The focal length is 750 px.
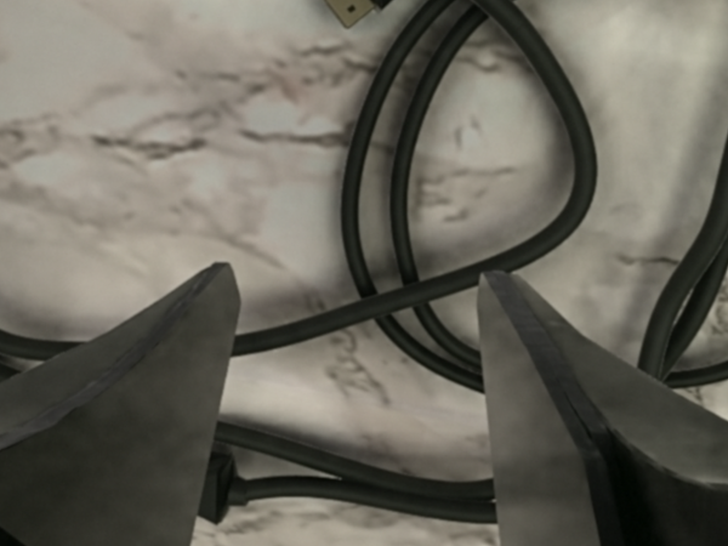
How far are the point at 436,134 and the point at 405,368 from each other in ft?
0.235

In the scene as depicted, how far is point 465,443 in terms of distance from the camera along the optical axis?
23.7cm

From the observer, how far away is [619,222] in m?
0.208

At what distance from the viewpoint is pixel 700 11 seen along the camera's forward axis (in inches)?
7.33

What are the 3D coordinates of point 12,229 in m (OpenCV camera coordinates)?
(-0.099, -0.013, 0.220)

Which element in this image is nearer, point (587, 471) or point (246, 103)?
point (587, 471)

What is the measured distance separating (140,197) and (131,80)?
1.28 inches

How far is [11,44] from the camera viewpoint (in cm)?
20.1

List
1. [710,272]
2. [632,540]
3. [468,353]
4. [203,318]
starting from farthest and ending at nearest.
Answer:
[468,353]
[710,272]
[203,318]
[632,540]

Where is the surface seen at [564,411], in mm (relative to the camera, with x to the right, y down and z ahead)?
(21, 14, 79)

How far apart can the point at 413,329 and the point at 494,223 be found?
0.131 feet

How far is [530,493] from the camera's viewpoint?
0.096m

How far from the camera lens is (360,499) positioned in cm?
22.6

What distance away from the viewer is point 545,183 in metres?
0.206

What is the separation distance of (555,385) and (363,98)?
0.432 feet

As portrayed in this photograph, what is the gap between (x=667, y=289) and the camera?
191mm

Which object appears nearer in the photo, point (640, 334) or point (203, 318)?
point (203, 318)
